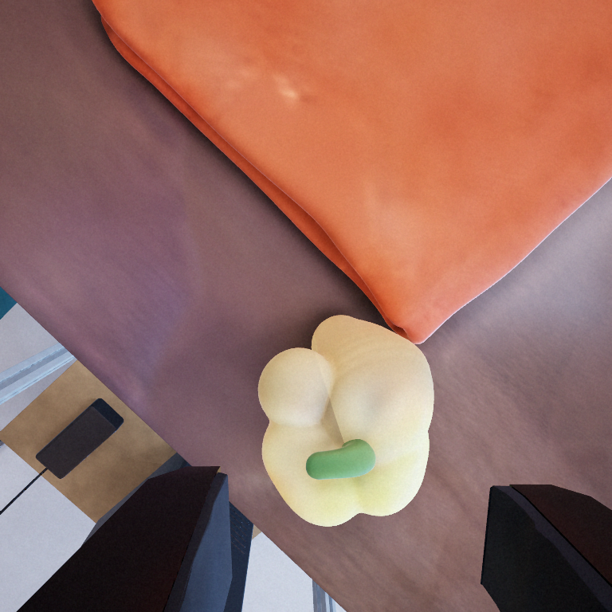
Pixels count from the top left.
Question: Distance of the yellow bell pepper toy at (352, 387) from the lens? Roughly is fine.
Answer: 0.10 metres.

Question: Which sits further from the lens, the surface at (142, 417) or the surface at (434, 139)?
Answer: The surface at (142, 417) is the more distant one.

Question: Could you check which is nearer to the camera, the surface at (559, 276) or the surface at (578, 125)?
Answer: It's the surface at (578, 125).

